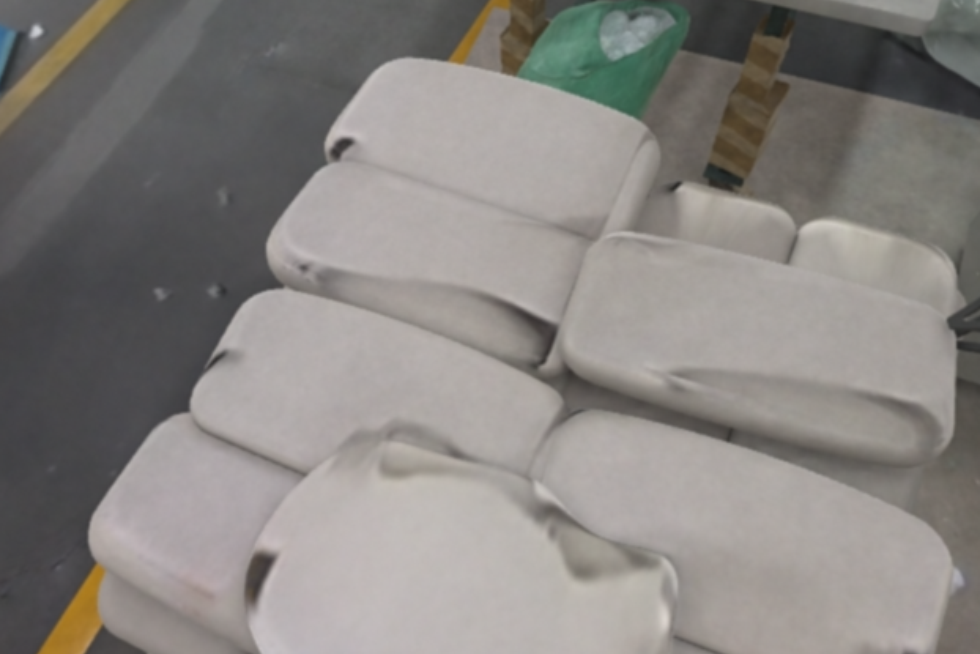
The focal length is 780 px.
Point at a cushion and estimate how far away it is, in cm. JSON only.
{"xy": [851, 404], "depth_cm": 84.8}
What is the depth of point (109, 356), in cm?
207.7
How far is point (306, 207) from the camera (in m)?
1.07
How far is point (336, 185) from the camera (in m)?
1.08
